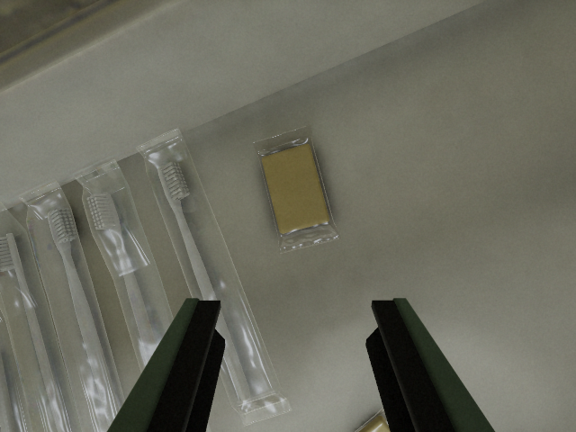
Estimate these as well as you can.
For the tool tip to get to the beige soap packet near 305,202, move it 0.8 centimeters right, 0.7 centimeters up and 9.4 centimeters forward.
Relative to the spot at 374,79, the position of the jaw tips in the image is lower.
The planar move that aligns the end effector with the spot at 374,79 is 5.4 centimeters right and 7.8 centimeters up.
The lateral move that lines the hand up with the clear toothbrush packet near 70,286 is 16.0 centimeters left.
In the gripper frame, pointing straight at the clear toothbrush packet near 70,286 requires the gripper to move down.
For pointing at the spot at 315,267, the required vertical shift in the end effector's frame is down.
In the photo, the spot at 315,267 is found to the right of the gripper.
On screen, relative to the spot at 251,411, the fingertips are higher.
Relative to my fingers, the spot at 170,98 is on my left.
